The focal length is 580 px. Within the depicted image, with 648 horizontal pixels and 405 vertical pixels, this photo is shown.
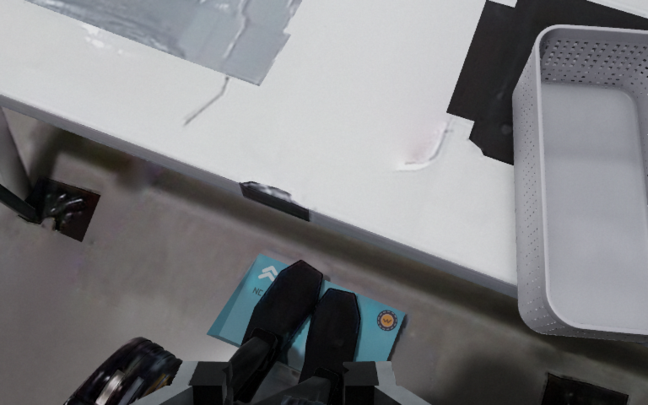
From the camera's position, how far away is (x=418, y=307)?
1075mm

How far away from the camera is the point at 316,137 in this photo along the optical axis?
0.37 meters

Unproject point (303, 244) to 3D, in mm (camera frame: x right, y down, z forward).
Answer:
(-40, 80, 1114)

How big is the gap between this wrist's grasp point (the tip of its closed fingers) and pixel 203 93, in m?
0.24

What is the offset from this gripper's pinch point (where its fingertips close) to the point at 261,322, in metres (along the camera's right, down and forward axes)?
(-0.096, 0.149, 0.807)

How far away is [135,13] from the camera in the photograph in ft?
1.30

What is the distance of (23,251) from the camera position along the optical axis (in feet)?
3.63

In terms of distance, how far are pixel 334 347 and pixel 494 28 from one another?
695 mm

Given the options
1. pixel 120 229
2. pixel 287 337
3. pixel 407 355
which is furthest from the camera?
pixel 120 229

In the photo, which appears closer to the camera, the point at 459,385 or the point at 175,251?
the point at 459,385

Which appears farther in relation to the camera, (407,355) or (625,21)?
(407,355)

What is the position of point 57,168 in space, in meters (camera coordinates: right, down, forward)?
(-0.533, -0.068, 1.164)

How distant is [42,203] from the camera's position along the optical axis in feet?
3.73

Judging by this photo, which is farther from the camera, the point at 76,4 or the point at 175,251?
the point at 175,251

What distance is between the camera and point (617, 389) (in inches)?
40.47

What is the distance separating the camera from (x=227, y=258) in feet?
3.62

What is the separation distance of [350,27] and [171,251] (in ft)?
2.64

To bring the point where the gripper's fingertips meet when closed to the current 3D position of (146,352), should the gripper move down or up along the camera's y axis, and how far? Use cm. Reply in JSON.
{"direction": "down", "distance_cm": 9.0}

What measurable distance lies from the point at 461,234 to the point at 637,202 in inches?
4.29

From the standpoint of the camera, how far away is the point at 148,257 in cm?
110.3

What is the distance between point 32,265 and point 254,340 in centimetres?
49.4

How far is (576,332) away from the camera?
300mm

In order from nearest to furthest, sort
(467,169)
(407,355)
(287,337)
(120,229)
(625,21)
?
(467,169), (625,21), (287,337), (407,355), (120,229)

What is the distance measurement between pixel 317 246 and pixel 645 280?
804 millimetres

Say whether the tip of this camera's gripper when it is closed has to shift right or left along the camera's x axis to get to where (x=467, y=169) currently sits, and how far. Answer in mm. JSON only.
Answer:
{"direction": "right", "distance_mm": 100}

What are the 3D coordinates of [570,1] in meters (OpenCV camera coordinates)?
(0.171, -0.139, 0.402)

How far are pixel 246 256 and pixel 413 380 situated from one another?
0.38 meters
